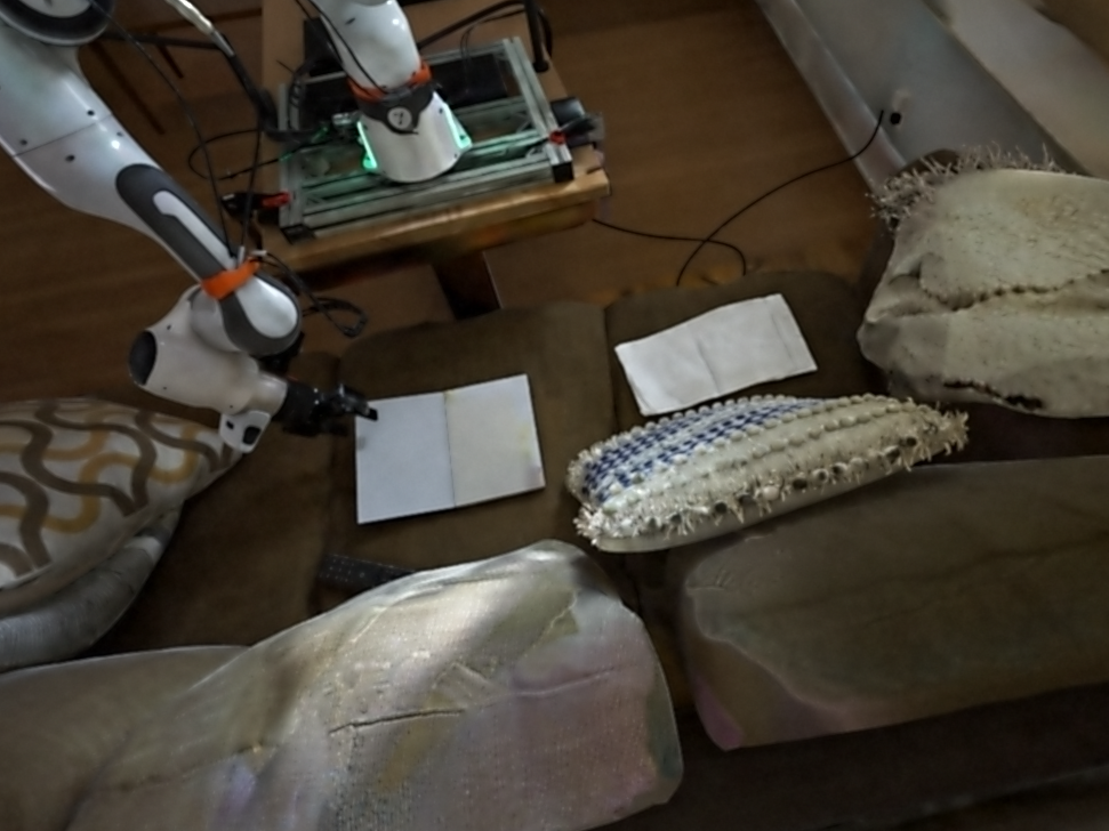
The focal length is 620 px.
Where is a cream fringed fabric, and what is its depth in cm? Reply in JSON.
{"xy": [994, 287], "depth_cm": 96.5}
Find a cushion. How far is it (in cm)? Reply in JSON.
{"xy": [836, 613], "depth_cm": 56.1}
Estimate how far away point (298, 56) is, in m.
1.408
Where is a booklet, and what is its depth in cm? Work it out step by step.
Position in the image: (471, 437)
Edge pixels: (356, 464), (536, 433)
Apparent size = √((536 - 356)² + (464 - 433)²) = 183 px
Real size ≈ 31.1 cm
Depth = focal length × real size / apparent size = 620 × 31.1 / 183 = 105.4 cm
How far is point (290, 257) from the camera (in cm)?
105.5
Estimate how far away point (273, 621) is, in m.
0.973
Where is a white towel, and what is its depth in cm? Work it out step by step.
Position in the image: (720, 336)
Edge pixels: (628, 379), (799, 329)
Apparent size = √((799 - 628)² + (379 - 329)²) = 178 px
Real size ≈ 34.8 cm
Depth = focal length × real size / apparent size = 620 × 34.8 / 178 = 121.2 cm
